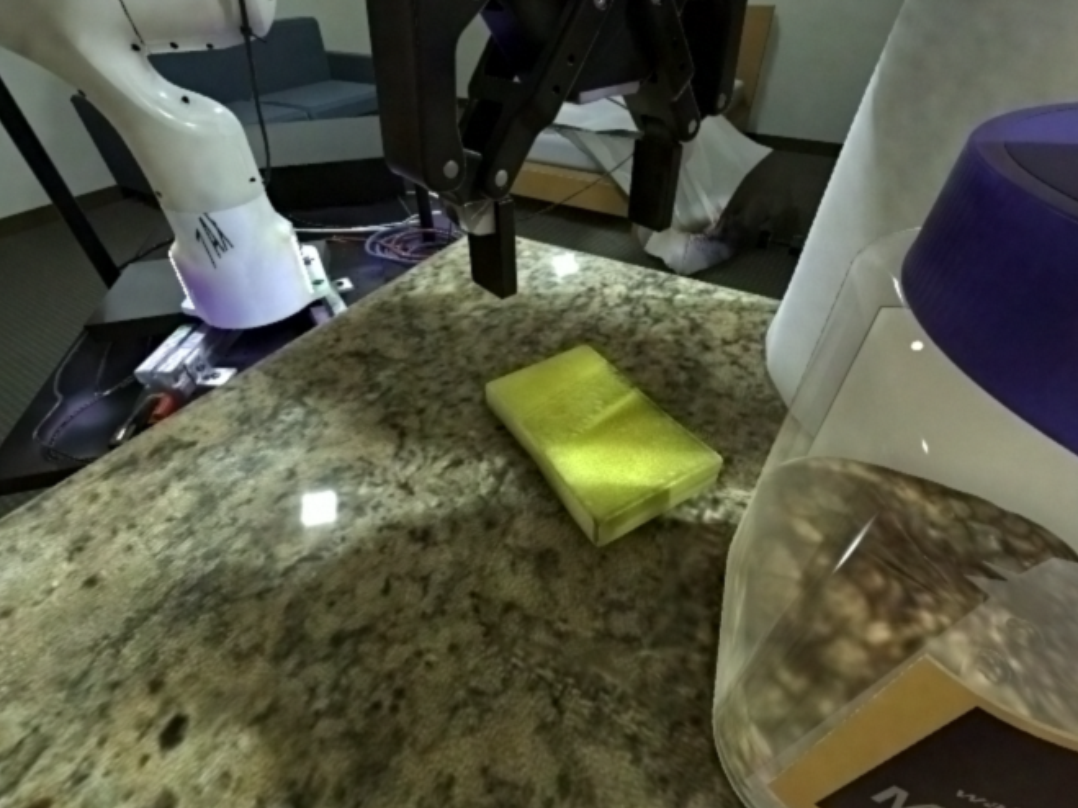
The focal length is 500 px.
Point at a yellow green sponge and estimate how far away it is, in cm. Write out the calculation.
Pixel: (574, 419)
Edges: (544, 475), (647, 397)
Size in pixels = √((647 − 544)² + (475 − 397)²) = 129 px
Real size ≈ 6.9 cm
Distance = focal length × real size / size in pixels = 500 × 6.9 / 129 = 26.7 cm
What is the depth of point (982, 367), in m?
0.075
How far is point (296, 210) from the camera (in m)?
1.117
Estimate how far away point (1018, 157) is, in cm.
7.9
